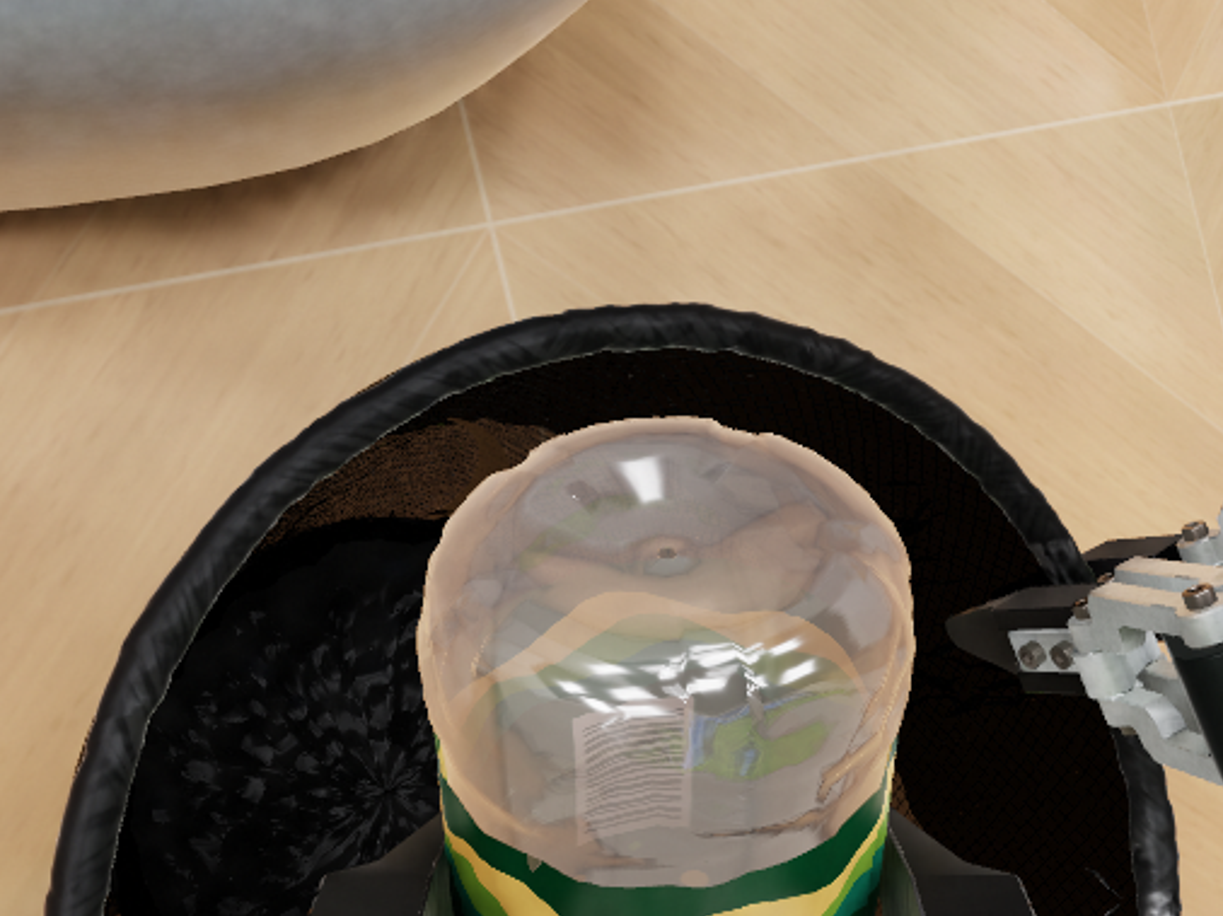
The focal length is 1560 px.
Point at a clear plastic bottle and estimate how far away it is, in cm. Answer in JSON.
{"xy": [629, 764], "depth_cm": 15.0}
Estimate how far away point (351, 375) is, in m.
0.683
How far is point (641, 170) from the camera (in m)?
0.743
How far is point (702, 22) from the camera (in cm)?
76.2
